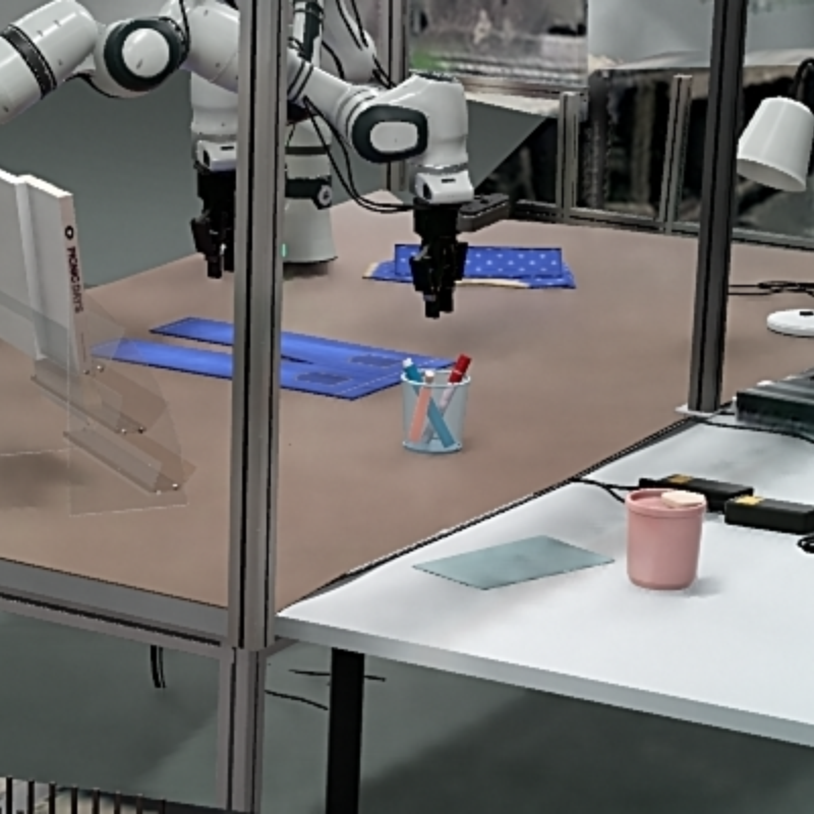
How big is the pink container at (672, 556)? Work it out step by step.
Physical span ≈ 12.3 cm
Opposite edges: (665, 488), (665, 589)
Apparent span = 589 - 488 = 101 px
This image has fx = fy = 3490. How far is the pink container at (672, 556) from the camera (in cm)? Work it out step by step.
Depth = focal length * physical span / apparent span = 3490 * 12.3 / 101 = 425.0 cm
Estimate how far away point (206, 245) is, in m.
5.37
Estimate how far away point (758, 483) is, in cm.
460.7
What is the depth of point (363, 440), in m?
4.76
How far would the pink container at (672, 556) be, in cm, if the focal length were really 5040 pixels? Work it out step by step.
Depth = focal length * physical span / apparent span = 5040 * 12.3 / 101 = 613.8 cm
